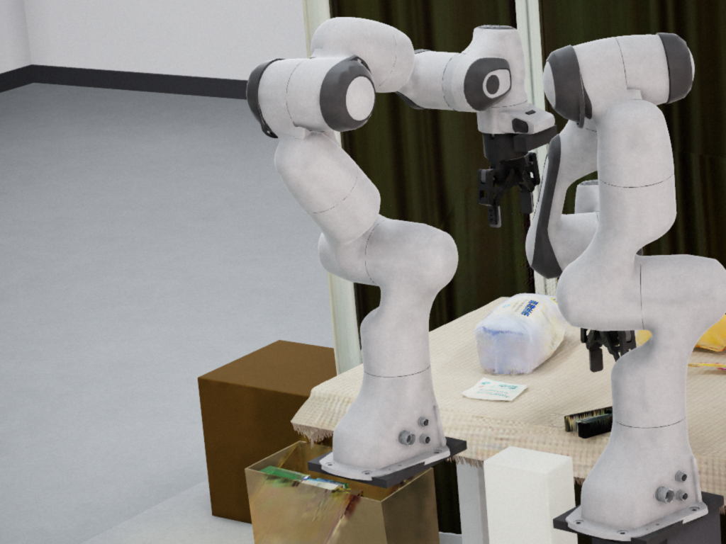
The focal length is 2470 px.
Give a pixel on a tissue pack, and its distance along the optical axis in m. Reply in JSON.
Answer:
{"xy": [498, 337], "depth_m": 4.406}

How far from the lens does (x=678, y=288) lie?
3591mm

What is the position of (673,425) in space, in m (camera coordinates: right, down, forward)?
(0.461, 0.228, 3.663)

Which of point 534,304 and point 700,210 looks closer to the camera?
point 534,304

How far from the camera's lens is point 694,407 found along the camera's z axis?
4.157m

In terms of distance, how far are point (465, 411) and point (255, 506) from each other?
1141mm

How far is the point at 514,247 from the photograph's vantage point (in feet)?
16.519

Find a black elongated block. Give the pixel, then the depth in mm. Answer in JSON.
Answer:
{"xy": [587, 428], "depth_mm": 4050}

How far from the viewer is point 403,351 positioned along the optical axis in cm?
397.0

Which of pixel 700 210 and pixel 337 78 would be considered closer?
pixel 337 78

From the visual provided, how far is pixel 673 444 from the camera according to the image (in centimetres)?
366.7

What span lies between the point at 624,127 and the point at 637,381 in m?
0.393

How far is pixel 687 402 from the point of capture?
4.184 metres

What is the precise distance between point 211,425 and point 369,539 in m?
0.714

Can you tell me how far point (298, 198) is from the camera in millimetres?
3810

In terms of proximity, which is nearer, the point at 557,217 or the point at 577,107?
the point at 577,107

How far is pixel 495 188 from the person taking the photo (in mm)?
4182

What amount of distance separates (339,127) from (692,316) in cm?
60.4

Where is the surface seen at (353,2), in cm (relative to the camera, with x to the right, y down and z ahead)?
(-2.0, -55.1, 504.0)
